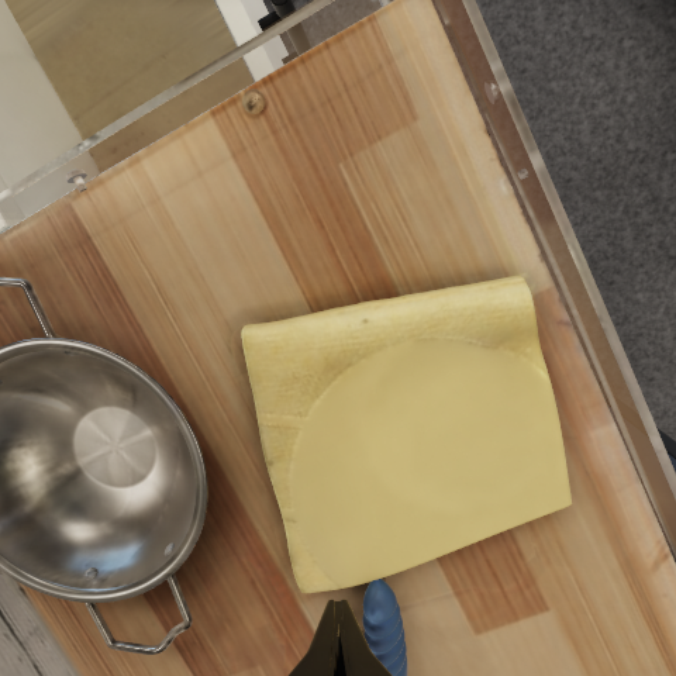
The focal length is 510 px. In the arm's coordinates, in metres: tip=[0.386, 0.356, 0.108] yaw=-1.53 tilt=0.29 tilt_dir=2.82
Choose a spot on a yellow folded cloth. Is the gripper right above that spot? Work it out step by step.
Yellow folded cloth: pixel (469, 404)
Going straight down, the gripper lands at: (348, 535)
Gap right in the picture ≈ 0.041 m
Gap up in the picture ≈ 0.051 m
Picture right, in the arm's axes = (cos(yaw), sin(yaw)) = (cos(-1.53), sin(-1.53)) = (0.041, -0.999)
Picture up, in the arm's axes = (-sin(yaw), cos(yaw)) = (0.999, 0.041)
Move = gap right * picture right + gap up * picture up = 0.041 * (0.041, -0.999) + 0.051 * (0.999, 0.041) = (0.053, -0.039) m
Goal = tip + move = (0.386, 0.356) + (0.053, -0.039) = (0.439, 0.317) m
Distance to move = sqrt(0.053^2 + (-0.039)^2) = 0.066 m
Lined up (within 0.02 m)? 0.066 >= 0.02, so no
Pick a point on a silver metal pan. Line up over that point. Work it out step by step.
Silver metal pan: pixel (102, 526)
Going straight down, the gripper lands at: (348, 535)
Gap right in the picture ≈ -0.098 m
Gap up in the picture ≈ -0.003 m
Picture right, in the arm's axes = (cos(yaw), sin(yaw)) = (cos(-1.53), sin(-1.53)) = (0.041, -0.999)
Picture up, in the arm's axes = (-sin(yaw), cos(yaw)) = (0.999, 0.041)
Move = gap right * picture right + gap up * picture up = -0.098 * (0.041, -0.999) + (-0.003) * (0.999, 0.041) = (-0.007, 0.098) m
Goal = tip + move = (0.386, 0.356) + (-0.007, 0.098) = (0.379, 0.454) m
Distance to move = sqrt((-0.007)^2 + 0.098^2) = 0.098 m
Lined up to begin with (within 0.02 m)? 0.098 >= 0.02, so no
